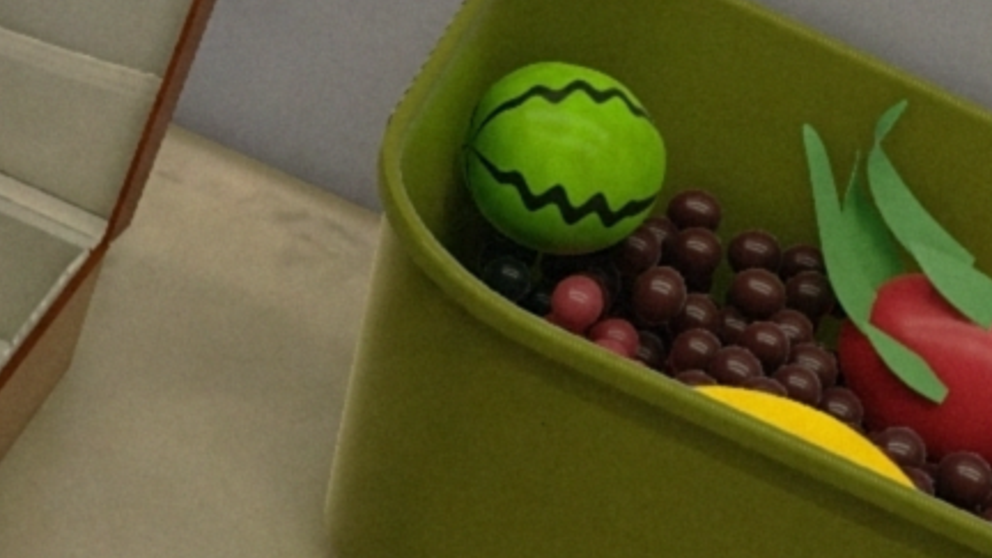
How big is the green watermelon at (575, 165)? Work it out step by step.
True span ~ 7.8 cm
Edges: (471, 113), (653, 205)
Span in pixels = sqrt((653 - 471)**2 + (205 - 113)**2) = 204 px
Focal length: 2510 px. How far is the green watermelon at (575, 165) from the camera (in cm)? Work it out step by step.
Distance = focal length * true span / span in pixels = 2510 * 7.8 / 204 = 96.0 cm
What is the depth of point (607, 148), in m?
0.94
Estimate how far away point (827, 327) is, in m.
1.05
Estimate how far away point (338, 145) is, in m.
1.09
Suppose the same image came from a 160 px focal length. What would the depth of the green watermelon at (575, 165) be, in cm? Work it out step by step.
Distance = focal length * true span / span in pixels = 160 * 7.8 / 204 = 6.1 cm
